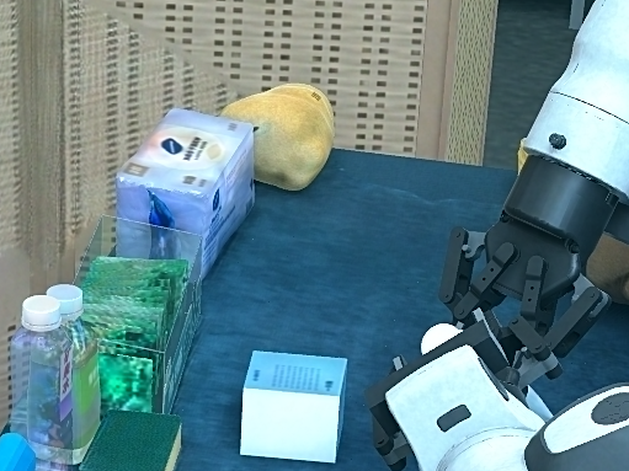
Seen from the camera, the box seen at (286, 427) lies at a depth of 187 cm.
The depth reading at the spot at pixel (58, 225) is 274 cm.
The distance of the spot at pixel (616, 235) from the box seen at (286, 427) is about 39 cm.
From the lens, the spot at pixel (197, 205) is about 214 cm away.
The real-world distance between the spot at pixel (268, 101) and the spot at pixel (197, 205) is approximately 27 cm.
